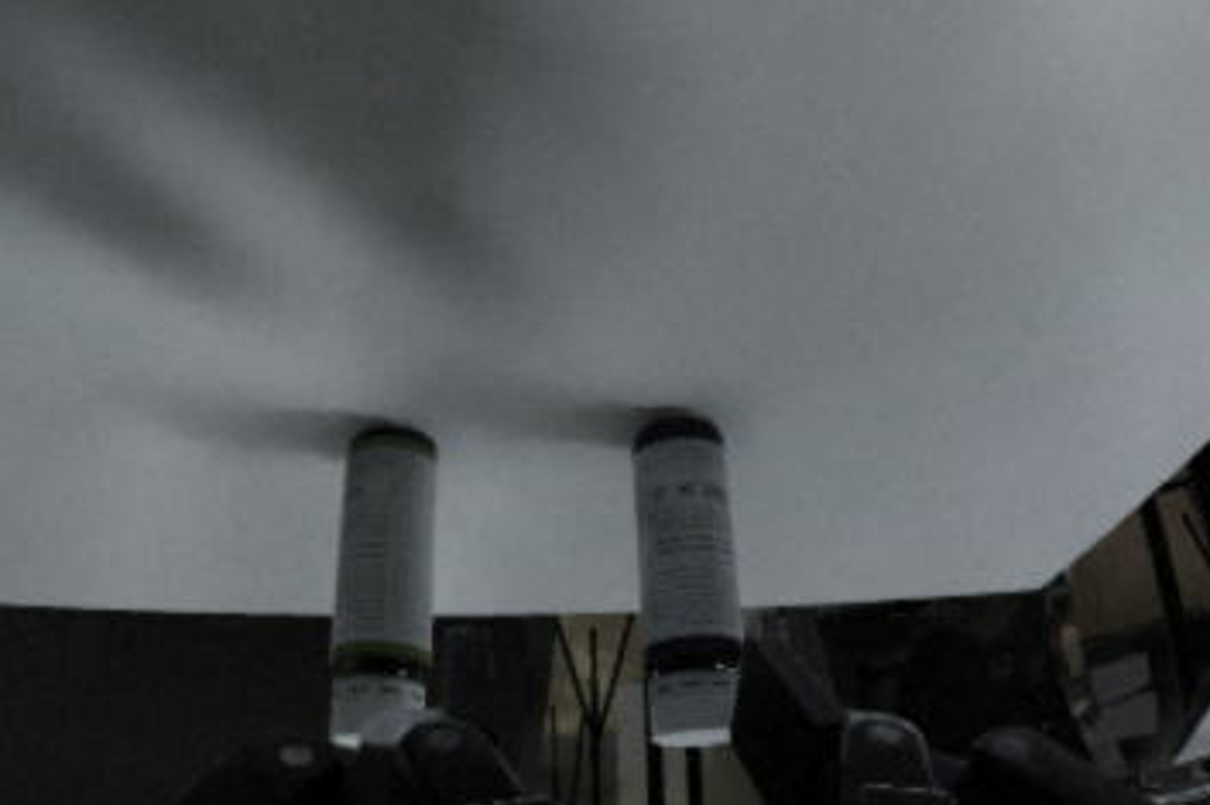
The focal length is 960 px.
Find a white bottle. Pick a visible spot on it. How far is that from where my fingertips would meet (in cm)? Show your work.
Where the fingertips would meet: at (611, 684), depth ≈ 16.8 cm
White bottle: at (707, 628), depth ≈ 20.6 cm
Forward = object depth - fingertip depth = 20.6 - 16.8 = 3.8 cm
Right of the fingertips ≈ 2.7 cm
Down from the fingertips ≈ -0.2 cm
Straight-line distance = √(forward² + right² + down²) = √(3.8² + 2.7² + (-0.2)²) = 4.7 cm
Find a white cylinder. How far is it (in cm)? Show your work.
Pixel: (371, 604)
Opposite edges: (339, 552), (434, 555)
Apparent span = √((434 - 339)² + (555 - 552)²) = 95 px
Physical span ≈ 2.3 cm
Distance = focal length · physical span / apparent span = 960 · 2.3 / 95 = 23.2 cm
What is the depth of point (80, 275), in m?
0.189
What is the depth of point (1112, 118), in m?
0.138
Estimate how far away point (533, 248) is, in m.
0.181
